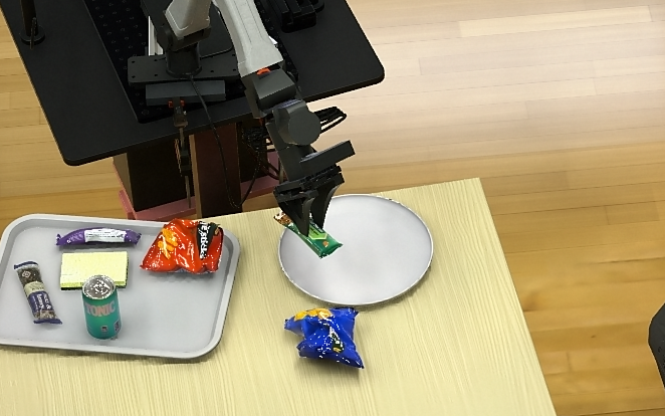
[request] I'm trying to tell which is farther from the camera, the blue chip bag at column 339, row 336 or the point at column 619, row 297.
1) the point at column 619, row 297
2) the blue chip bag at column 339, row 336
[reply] 1
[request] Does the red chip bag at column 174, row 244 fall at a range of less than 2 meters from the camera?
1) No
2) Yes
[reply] 1
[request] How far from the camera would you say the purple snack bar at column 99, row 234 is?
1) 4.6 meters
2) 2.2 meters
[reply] 1
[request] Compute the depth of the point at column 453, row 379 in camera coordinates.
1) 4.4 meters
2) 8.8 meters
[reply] 1
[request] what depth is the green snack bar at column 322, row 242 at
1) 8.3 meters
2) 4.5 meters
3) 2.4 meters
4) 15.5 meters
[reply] 2
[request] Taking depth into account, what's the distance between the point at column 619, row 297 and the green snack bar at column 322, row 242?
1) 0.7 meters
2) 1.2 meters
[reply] 2
